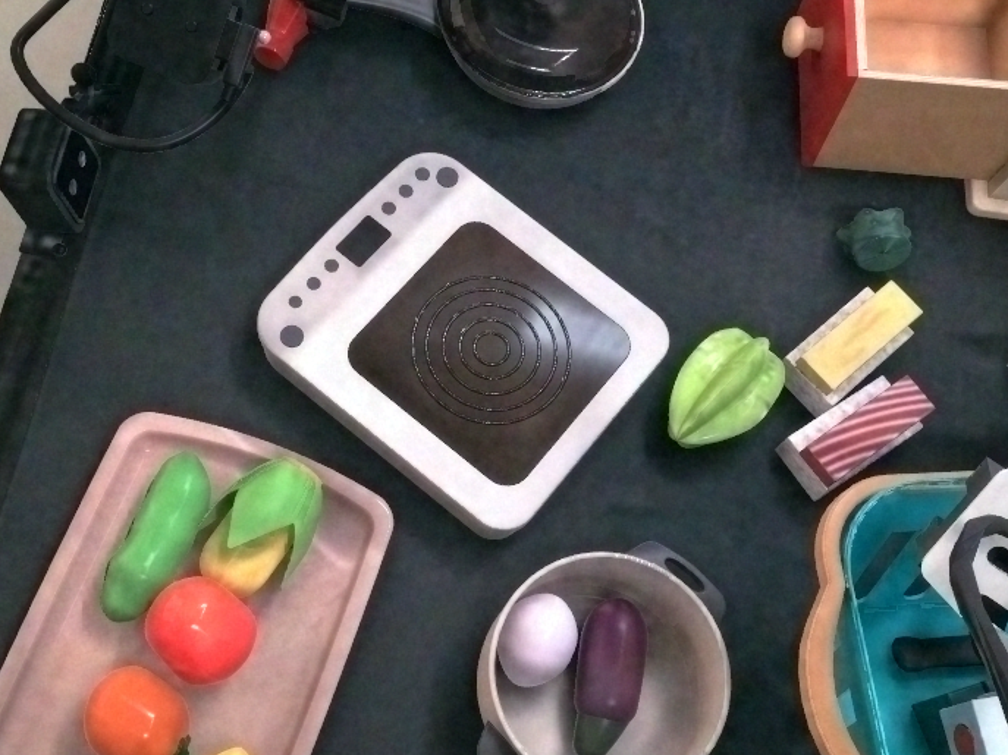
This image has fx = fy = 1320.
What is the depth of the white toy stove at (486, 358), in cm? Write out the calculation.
Real size ≈ 17.8 cm
Endpoints: (329, 230), (592, 445)
Size in pixels = sqrt((592 - 329)^2 + (445 - 230)^2) = 340 px
Depth = focal length * real size / size in pixels = 1320 * 17.8 / 340 = 69.1 cm
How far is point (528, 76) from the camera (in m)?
0.73
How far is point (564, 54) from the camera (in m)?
0.74
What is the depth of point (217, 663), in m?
0.60
